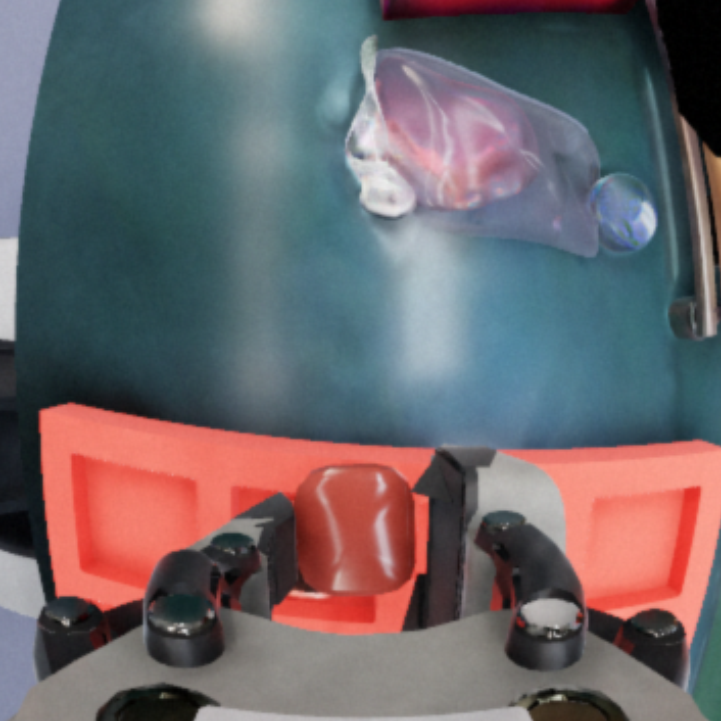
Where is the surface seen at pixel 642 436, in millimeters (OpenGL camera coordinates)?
(118, -37, -193)

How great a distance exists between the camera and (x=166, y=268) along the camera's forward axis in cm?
18.9

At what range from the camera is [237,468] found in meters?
0.170

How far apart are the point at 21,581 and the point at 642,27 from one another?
0.915 m

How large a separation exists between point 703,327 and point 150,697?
199 millimetres

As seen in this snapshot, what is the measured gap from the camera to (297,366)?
0.627 feet

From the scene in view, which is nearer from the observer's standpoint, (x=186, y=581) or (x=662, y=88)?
(x=186, y=581)

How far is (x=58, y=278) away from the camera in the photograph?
189 mm

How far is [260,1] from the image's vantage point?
0.179m

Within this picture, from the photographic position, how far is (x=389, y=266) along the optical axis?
0.188 metres

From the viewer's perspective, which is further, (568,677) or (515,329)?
(515,329)

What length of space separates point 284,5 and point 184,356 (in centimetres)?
15.6

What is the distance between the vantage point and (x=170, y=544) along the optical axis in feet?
0.609

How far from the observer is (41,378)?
0.193 metres

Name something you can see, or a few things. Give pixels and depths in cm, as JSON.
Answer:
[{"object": "reddish-brown rounded block", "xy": [342, 525], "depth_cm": 13.5}, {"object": "translucent plastic bag", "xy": [536, 166], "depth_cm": 16.7}, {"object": "twisted whitish wrapping", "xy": [370, 127], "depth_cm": 17.3}]

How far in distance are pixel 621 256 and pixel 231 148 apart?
0.545 ft

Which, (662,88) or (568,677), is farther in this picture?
(662,88)

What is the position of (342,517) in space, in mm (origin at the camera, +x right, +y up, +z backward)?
(-5, -43, -134)
